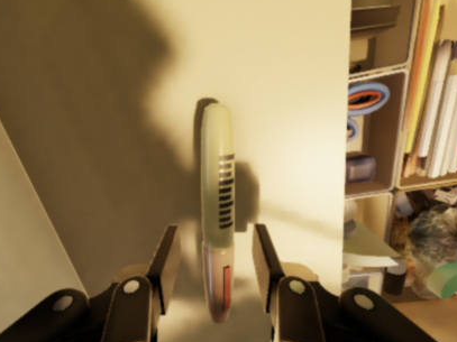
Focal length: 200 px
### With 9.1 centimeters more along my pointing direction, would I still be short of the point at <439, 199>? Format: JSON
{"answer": true}

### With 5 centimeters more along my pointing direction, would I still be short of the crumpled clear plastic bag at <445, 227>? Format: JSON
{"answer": true}

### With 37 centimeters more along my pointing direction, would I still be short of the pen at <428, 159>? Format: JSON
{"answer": false}

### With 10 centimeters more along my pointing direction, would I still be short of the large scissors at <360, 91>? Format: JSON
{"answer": true}

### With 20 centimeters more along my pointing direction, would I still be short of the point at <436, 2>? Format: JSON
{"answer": false}

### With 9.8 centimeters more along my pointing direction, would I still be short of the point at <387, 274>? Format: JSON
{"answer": true}

